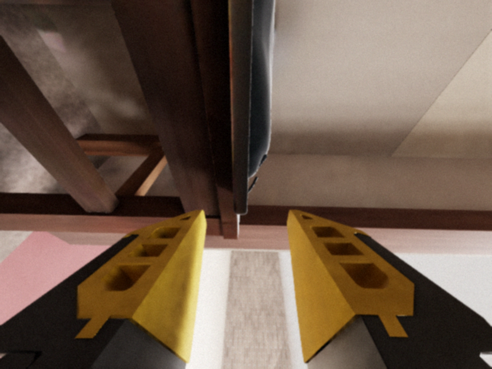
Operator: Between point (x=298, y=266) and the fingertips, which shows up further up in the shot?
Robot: the fingertips
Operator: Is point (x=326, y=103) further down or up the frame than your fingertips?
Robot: up
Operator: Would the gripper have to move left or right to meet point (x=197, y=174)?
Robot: left
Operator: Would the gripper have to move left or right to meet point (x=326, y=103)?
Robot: right
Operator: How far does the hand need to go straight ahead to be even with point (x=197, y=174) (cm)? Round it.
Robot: 8
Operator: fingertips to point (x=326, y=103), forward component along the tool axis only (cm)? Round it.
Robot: 39
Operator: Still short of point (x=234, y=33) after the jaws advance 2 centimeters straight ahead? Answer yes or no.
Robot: yes
